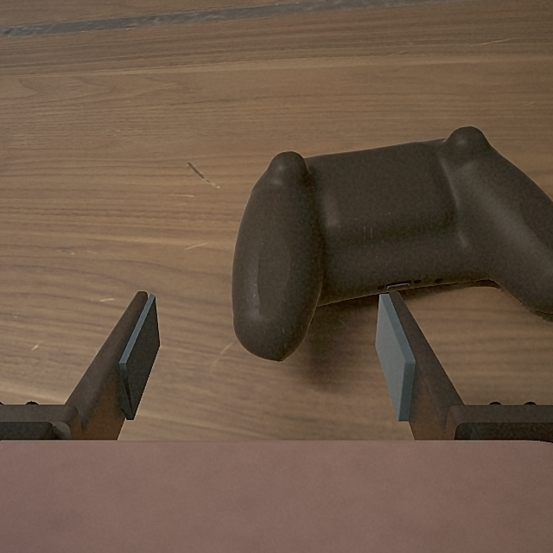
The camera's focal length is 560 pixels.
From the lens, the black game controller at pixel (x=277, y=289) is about 0.23 m away.
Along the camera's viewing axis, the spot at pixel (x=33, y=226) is 0.38 m out.
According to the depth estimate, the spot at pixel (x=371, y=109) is 0.38 m from the camera.
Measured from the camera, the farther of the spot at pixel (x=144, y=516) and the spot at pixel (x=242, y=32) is the spot at pixel (x=242, y=32).
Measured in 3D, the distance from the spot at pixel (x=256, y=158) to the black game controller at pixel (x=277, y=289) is 0.16 m.
